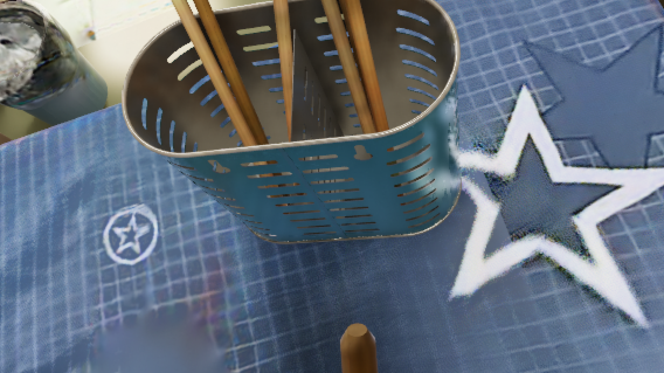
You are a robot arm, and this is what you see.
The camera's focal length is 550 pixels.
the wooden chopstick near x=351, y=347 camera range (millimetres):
74
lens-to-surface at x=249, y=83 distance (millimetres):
320
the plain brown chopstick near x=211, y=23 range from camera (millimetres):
259
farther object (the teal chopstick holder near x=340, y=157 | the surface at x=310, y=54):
surface at x=310, y=54
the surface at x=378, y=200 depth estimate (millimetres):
290
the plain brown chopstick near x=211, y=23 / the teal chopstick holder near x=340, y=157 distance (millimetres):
91
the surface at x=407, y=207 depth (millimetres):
302
